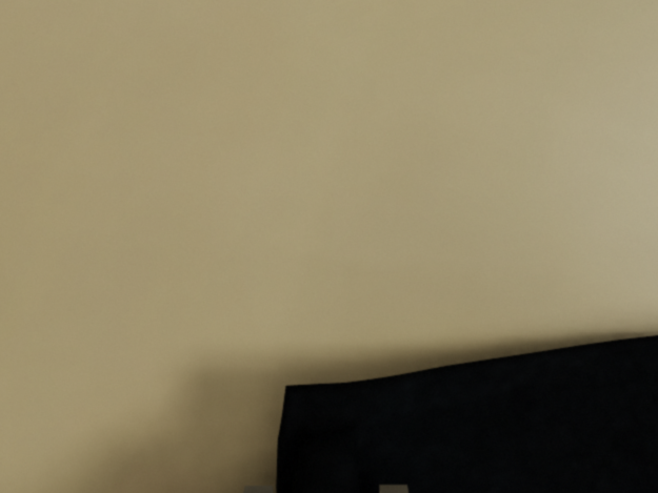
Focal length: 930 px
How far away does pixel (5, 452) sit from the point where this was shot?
It's roughly 16.7 centimetres from the lens.
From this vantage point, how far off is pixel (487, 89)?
Around 16.7 centimetres.
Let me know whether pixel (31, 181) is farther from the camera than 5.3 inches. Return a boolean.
true
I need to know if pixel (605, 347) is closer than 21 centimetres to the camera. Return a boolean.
true
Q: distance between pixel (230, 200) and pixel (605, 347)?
About 7.0 centimetres.
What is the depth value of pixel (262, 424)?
I'd estimate 16.6 centimetres.
